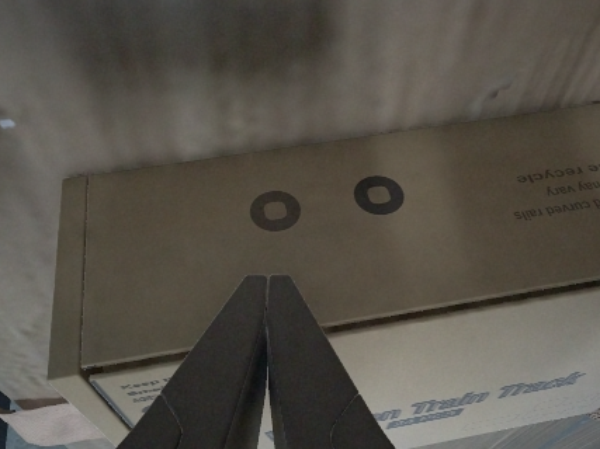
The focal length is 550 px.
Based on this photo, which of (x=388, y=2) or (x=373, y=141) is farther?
(x=373, y=141)

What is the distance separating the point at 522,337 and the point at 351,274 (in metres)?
0.05

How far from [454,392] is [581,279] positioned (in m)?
0.07

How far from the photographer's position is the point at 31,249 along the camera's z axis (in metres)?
0.18

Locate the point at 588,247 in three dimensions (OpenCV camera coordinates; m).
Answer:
(0.075, 0.006, 0.145)

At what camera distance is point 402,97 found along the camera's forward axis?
0.528ft

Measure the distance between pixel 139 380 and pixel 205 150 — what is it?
0.07 metres

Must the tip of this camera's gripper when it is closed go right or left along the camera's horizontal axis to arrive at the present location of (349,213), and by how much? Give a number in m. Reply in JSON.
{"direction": "right", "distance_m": 0.020}

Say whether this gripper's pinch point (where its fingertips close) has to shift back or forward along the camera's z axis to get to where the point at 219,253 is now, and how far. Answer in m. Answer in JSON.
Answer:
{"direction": "forward", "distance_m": 0.037}

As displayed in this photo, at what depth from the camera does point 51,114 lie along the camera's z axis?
0.464 ft

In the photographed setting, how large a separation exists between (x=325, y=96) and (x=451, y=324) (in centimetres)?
7.0

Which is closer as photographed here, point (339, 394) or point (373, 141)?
point (339, 394)

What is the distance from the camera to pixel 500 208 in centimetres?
15.3

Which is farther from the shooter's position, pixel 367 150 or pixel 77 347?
pixel 367 150

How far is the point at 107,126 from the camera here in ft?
0.49

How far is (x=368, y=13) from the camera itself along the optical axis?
13.6 centimetres

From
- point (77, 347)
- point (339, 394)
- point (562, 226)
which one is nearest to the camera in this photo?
point (339, 394)

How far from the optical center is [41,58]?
0.13m

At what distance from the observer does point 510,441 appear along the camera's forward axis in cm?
62.2

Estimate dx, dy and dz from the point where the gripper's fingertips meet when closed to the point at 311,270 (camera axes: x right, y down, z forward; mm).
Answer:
(9, -2, 34)

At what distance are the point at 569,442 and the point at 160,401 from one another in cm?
76.9

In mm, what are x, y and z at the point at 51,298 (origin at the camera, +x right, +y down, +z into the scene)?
(-96, 28, 210)

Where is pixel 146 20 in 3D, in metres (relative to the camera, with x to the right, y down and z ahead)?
(-0.035, -0.047, 0.125)

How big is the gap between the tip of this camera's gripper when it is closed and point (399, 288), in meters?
0.04

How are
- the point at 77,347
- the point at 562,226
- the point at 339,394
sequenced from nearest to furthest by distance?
the point at 339,394, the point at 77,347, the point at 562,226

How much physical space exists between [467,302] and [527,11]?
77mm

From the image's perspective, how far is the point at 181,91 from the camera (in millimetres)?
144
